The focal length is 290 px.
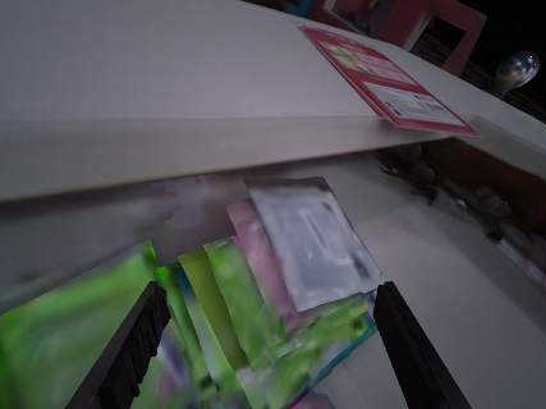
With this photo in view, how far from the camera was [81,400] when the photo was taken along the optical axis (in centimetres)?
8.4

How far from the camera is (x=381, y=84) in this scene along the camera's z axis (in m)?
0.27

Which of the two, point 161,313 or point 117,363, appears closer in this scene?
point 117,363

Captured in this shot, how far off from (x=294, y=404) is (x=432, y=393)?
115mm

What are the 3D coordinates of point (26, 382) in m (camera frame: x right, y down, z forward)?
(-0.124, 0.090, 0.147)

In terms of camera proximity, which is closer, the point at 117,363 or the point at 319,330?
the point at 117,363

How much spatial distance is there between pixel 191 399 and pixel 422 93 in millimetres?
340

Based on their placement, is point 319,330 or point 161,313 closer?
point 161,313

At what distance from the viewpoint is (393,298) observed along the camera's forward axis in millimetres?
120

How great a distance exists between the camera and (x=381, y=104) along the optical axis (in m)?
0.23

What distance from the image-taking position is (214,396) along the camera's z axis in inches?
6.78

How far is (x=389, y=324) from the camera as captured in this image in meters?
0.12

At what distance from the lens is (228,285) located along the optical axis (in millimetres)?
181

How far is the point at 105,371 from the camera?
9.2cm

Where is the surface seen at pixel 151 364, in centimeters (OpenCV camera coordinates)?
(-6.9, 9.2, 16.6)

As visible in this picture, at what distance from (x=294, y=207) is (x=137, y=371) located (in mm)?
146

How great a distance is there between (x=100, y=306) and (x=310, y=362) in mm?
132
